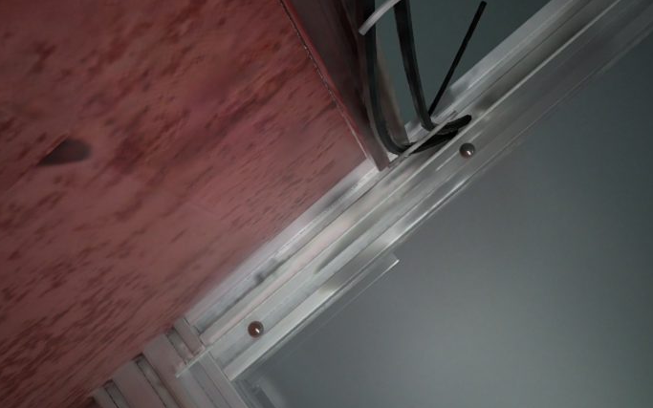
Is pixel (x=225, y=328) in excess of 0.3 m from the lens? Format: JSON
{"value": true}
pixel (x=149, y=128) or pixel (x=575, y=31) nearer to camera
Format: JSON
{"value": "pixel (x=149, y=128)"}
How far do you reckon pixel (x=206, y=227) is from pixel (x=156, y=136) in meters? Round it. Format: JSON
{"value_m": 0.12}
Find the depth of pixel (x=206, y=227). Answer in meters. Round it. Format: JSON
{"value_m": 0.38}
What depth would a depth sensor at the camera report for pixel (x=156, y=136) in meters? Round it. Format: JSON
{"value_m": 0.27}
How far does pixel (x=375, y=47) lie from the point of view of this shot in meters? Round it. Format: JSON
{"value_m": 0.28}
